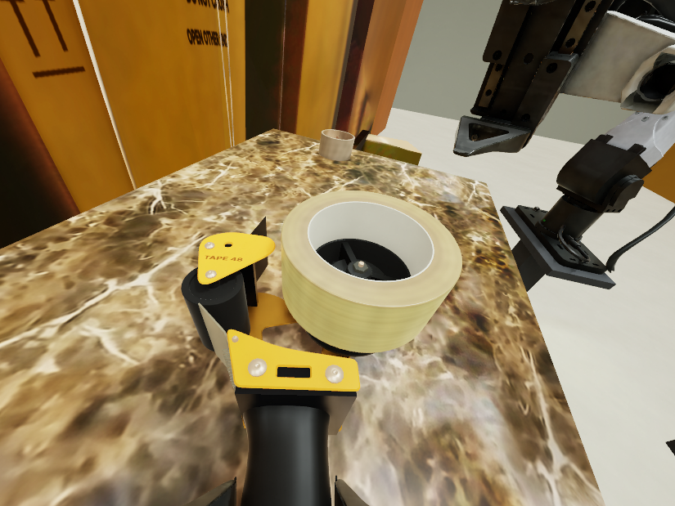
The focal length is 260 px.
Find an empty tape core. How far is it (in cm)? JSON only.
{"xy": [344, 145], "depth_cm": 62.0}
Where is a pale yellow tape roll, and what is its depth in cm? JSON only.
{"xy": [368, 307], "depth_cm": 12.6}
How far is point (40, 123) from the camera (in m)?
0.464
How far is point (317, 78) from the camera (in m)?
1.438
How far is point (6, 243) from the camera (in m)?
0.744
